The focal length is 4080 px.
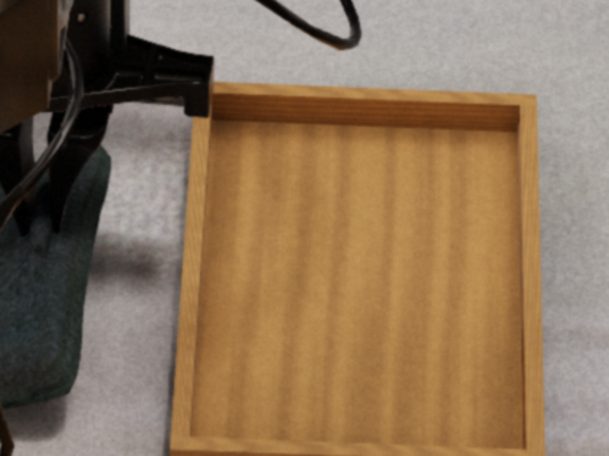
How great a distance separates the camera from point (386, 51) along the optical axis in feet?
6.47

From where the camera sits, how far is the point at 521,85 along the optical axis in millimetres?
1956

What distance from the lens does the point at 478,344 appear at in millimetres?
1811

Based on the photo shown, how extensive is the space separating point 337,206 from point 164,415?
148 millimetres

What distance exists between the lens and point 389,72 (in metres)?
1.96

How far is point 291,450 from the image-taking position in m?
1.74

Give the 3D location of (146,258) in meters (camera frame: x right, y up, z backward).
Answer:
(-0.072, -0.014, -1.860)

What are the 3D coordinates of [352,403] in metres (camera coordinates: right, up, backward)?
(0.021, -0.077, -1.782)

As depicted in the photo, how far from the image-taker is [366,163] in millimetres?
1897

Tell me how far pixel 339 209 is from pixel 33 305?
17.5cm

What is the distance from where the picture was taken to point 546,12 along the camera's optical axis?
2.00 metres

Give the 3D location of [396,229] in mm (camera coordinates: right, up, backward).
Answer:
(42, -1, -1865)

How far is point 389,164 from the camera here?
1.90 m

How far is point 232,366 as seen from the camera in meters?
1.80
